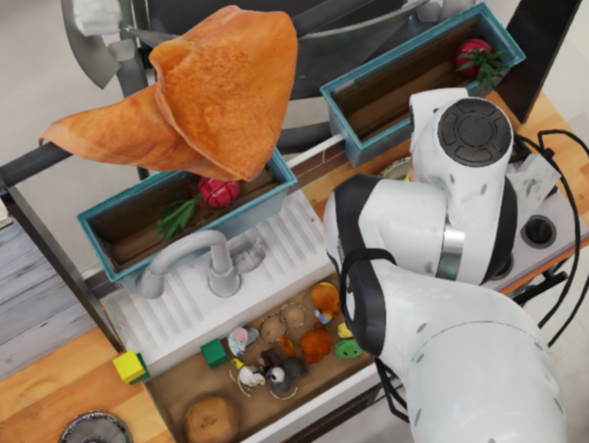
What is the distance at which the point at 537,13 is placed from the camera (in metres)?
1.171

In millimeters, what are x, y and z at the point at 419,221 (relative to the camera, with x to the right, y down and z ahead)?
(118, 0, 864)

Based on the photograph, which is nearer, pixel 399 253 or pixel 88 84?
pixel 399 253

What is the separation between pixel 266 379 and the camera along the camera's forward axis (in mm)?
1314

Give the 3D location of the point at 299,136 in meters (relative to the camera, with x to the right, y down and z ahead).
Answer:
(0.008, -0.138, 1.490)

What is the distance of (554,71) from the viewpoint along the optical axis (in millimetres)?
2045

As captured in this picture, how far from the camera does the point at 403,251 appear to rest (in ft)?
2.849

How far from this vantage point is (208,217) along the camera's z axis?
3.819ft

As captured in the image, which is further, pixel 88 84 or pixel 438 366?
pixel 88 84

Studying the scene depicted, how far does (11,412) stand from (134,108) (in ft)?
1.930

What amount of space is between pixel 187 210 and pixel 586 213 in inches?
22.70

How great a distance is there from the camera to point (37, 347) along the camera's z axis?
1188 millimetres

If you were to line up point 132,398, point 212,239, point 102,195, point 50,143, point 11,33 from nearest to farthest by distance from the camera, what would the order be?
point 50,143, point 212,239, point 132,398, point 102,195, point 11,33

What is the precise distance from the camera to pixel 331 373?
1.312m

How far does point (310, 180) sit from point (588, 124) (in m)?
0.940

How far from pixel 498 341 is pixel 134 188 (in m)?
0.620

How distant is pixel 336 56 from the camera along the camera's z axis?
1.269m
